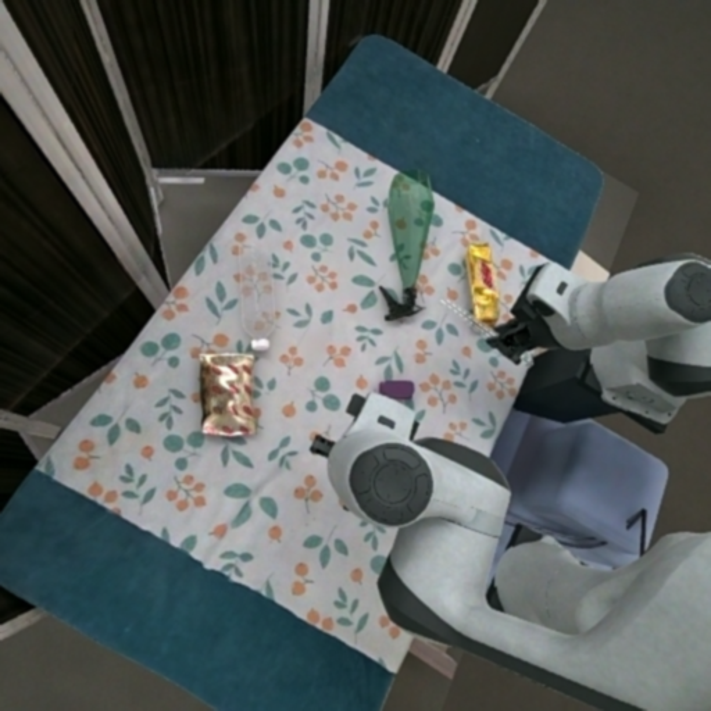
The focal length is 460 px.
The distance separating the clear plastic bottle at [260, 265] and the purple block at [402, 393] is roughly 0.363 m.
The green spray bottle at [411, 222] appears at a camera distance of 0.944 m.
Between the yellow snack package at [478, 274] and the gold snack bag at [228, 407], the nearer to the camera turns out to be the gold snack bag.
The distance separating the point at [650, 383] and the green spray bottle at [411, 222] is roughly 0.570 m.
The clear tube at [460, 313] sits 0.814 m from the camera.
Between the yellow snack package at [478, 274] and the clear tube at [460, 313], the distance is 0.199 m.
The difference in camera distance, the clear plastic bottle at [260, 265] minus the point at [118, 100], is -0.337 m.
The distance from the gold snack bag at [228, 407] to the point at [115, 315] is 0.541 m.
